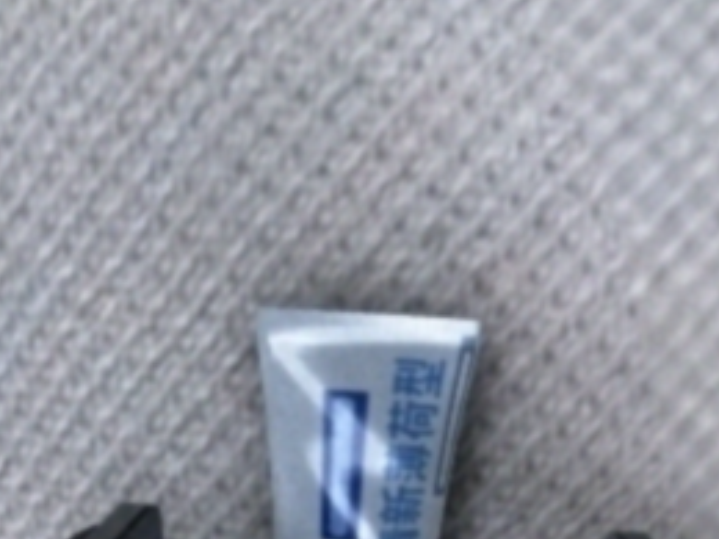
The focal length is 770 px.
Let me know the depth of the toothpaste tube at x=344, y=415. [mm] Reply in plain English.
The toothpaste tube at x=344, y=415 has a depth from the camera of 167 mm.
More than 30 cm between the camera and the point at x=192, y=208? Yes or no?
No.
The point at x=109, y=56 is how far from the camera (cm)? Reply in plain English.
The point at x=109, y=56 is at a depth of 18.3 cm.
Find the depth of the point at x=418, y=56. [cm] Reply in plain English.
The distance from the camera to the point at x=418, y=56 is 17.8 cm.
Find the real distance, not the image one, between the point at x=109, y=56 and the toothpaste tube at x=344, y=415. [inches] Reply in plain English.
The straight-line distance between the point at x=109, y=56 and the toothpaste tube at x=344, y=415 is 4.2 in.
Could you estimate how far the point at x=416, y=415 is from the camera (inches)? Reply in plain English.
The distance from the camera to the point at x=416, y=415 is 6.6 in.
